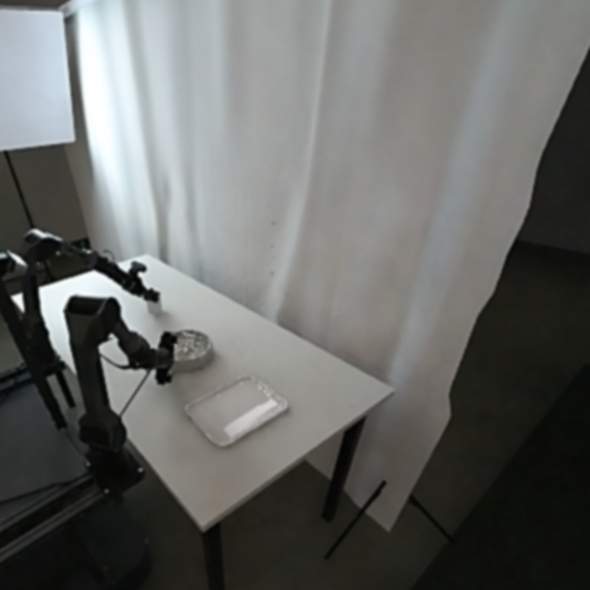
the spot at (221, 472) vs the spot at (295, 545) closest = the spot at (221, 472)
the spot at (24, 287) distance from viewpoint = 38 inches
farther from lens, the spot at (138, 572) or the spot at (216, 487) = the spot at (138, 572)
